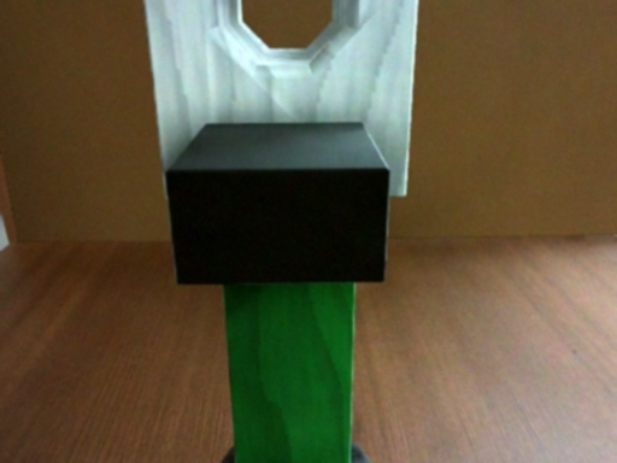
Operator: Depth reading at the mast at (266, 189) in m? Number only.
Robot: 0.034
Operator: By how much does the camera's distance to point (451, 218) exceed its distance to point (339, 377) in m? Number only.
Robot: 0.658
Operator: Is point (129, 392) nearer the camera than point (523, 101) is? True or false?
Robot: True.
Operator: Which is closer to where the photo was taken from, point (533, 189) or point (124, 362)?
Robot: point (124, 362)
Operator: I'd like the distance from the camera to point (409, 228). (Unit: m) Number only.
Robot: 0.725
Operator: How far apart are the mast at (266, 189) and point (129, 392) in real space, point to point in m? Number only.
Robot: 0.450
